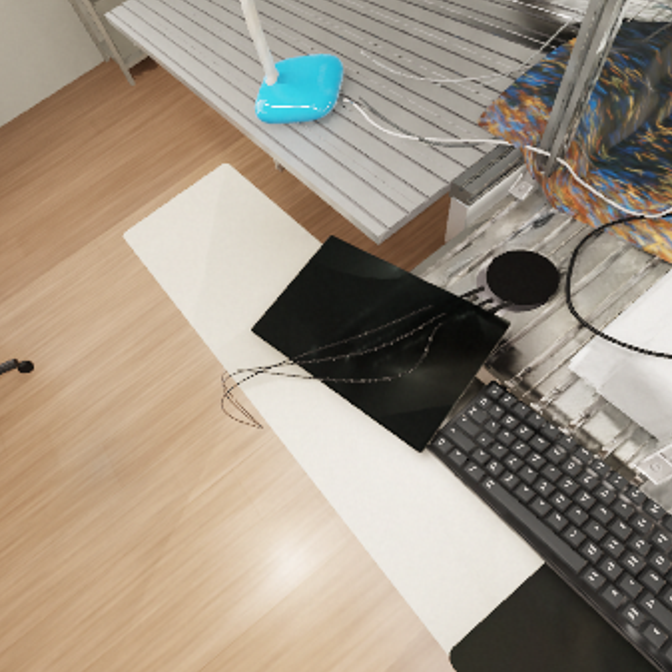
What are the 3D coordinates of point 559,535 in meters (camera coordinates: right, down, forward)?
(0.238, 0.218, 0.491)

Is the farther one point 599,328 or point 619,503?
point 599,328

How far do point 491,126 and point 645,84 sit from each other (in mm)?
235

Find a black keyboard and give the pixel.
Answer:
(507, 441)

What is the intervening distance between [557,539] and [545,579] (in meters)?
0.046

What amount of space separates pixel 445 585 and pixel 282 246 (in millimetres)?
560

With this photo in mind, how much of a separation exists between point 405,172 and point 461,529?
51.3 centimetres

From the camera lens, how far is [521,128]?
26.21 inches

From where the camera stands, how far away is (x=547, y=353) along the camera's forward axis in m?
0.599

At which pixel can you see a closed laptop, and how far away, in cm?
(314, 302), 65.5 cm

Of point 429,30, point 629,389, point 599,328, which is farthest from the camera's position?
point 429,30

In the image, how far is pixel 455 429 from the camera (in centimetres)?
54.9

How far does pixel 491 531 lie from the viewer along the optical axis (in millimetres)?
515

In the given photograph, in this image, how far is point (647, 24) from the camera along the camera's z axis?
2.393ft

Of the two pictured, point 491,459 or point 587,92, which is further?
point 587,92

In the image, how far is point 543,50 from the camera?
2.455ft

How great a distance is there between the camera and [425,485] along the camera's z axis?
1.780 feet

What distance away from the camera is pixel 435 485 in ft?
1.777

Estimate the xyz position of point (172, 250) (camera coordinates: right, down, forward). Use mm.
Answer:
(-330, -170, 769)
